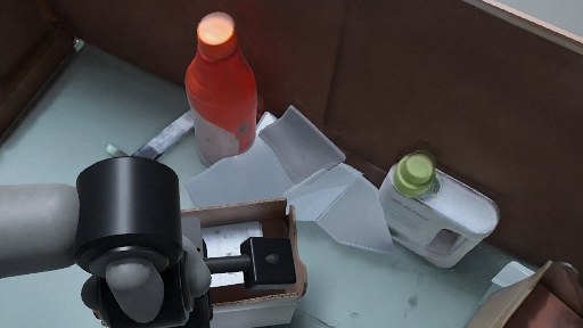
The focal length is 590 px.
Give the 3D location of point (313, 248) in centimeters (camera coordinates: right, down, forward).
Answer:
(3.2, 12.1, 84.7)

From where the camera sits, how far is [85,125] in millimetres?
909

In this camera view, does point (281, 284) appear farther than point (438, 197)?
No

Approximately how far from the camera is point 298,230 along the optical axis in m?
0.857

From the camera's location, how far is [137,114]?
3.023 feet

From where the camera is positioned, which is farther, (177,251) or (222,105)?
(222,105)

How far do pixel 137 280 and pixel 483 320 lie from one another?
1.755ft

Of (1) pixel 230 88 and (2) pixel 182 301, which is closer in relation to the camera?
(2) pixel 182 301

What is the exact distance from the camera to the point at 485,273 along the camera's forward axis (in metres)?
0.845

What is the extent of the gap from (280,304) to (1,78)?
1.801 feet

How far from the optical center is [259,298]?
2.036ft

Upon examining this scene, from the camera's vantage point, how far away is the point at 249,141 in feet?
2.710

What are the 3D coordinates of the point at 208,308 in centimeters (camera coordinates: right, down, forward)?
(-7.0, 12.2, 50.1)

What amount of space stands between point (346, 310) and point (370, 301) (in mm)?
36

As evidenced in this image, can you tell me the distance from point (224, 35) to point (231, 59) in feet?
0.111

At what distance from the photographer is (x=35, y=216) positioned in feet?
1.106

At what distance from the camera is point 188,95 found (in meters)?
0.732
